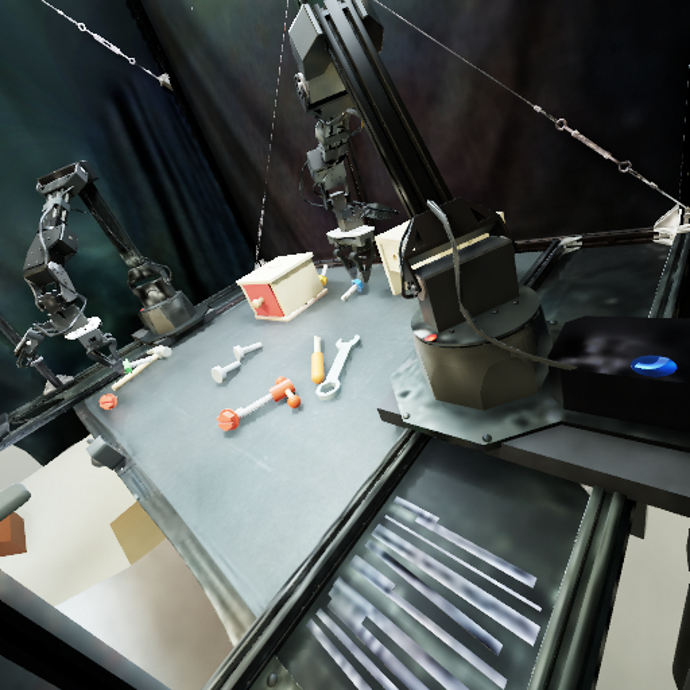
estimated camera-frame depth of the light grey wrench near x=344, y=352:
59.6 cm
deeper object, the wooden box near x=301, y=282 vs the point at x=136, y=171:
the point at x=136, y=171
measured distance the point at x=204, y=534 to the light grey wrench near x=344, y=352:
32.4 cm
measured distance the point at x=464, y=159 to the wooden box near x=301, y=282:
43.3 cm
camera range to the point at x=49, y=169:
94.5 cm
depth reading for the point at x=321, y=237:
109.5 cm
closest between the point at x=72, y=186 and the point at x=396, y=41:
the point at x=396, y=41
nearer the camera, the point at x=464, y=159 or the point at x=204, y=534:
the point at x=204, y=534
